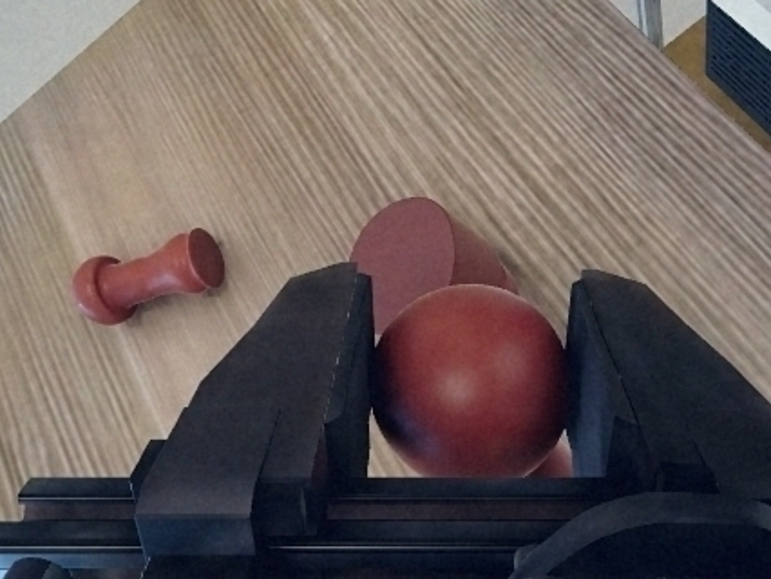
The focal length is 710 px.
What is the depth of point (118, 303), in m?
0.276
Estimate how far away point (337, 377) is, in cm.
8.3
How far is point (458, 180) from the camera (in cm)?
26.0
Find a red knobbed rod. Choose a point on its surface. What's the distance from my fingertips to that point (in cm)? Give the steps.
Where the fingertips would meet: pixel (468, 328), depth ~ 11.4 cm
Red knobbed rod: pixel (111, 304), depth ~ 27.5 cm
Ahead = object depth - fingertip depth = 27.5 - 11.4 = 16.1 cm
Right of the fingertips ~ -13.3 cm
Down from the fingertips ~ 0.0 cm
Total distance = sqrt(ahead**2 + right**2 + down**2) = sqrt(16.1**2 + (-13.3)**2 + 0.0**2) = 20.9 cm
